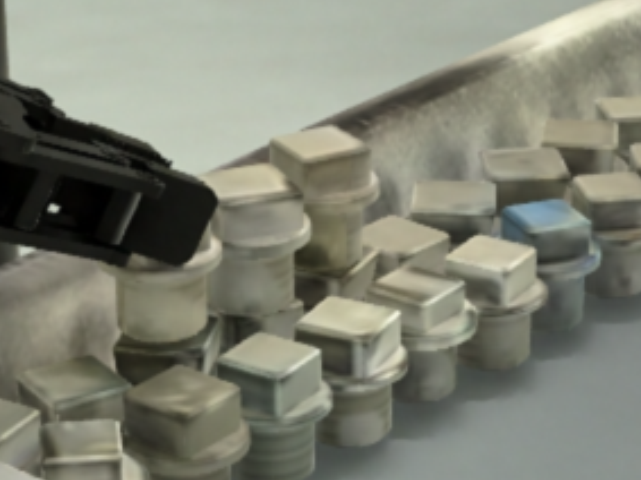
**Question:** Compared with pixel column 361, row 376, is pixel column 424, row 175 farther from the camera?
**Answer:** Yes

**Question:** In this picture, how far from the camera is pixel column 628, row 220? Use centimetres. Leave out the unit.
**Answer:** 56.8

**Question:** What's the distance to pixel column 198, row 415 from the camera position? Use centimetres. Leave out the unit.
**Answer:** 45.9

**Question:** Less than 80 centimetres between the lens and pixel column 587, row 426?
**Answer:** Yes

**Question:** Depth of pixel column 146, row 164 from the viewer? Use centimetres. Leave out the unit.
**Answer:** 46.2

